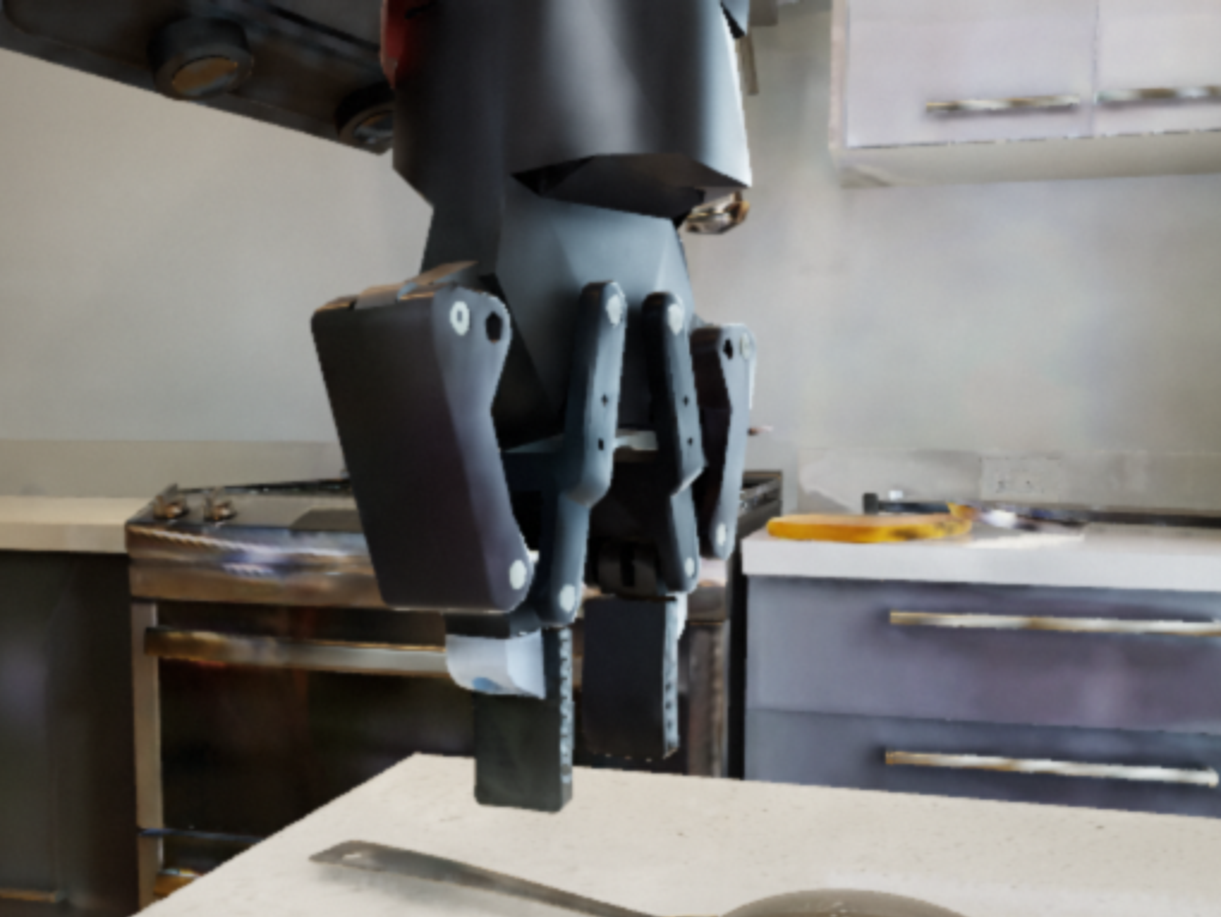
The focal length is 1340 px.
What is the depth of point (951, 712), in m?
1.49
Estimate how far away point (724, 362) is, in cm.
31.9
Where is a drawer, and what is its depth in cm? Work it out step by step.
Pixel: (922, 628)
Edges: (1030, 723), (1036, 584)
Size in pixels = sqrt((1036 - 1030)**2 + (723 - 584)**2) = 139 px
Physical size ~ 15.2 cm
Depth = focal length * physical size / size in pixels = 1340 * 15.2 / 139 = 146.5 cm
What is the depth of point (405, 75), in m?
0.27
